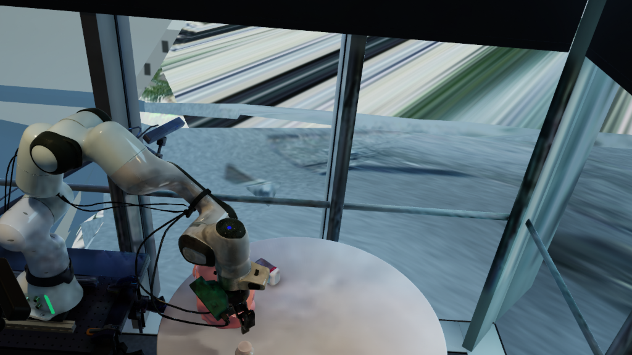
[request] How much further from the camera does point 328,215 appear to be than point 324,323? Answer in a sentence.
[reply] I'd say 0.8 m.
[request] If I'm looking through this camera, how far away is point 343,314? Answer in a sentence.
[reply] It's roughly 1.7 m from the lens.
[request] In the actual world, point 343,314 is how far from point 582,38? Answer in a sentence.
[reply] They're about 1.3 m apart.
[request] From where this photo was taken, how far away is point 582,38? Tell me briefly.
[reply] About 2.0 m from the camera.
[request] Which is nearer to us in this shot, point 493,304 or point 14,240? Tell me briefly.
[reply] Looks like point 14,240.
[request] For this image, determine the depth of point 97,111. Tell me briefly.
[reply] Estimated at 1.3 m.
